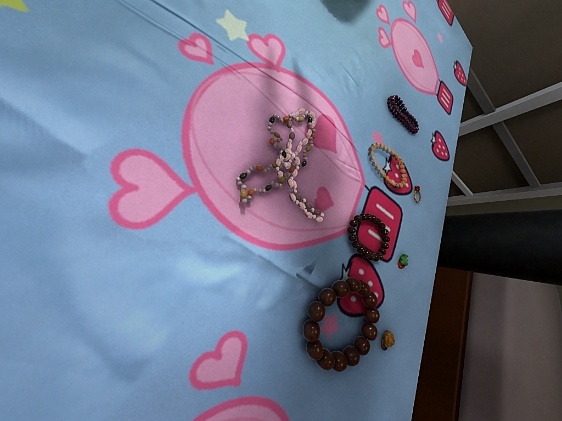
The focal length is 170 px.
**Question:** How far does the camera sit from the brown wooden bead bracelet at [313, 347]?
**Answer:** About 168 millimeters

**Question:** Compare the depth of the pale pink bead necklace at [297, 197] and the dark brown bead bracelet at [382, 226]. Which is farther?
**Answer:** The dark brown bead bracelet

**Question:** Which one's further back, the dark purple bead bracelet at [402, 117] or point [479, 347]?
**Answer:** Point [479, 347]

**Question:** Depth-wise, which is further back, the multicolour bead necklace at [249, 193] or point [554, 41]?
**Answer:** Point [554, 41]

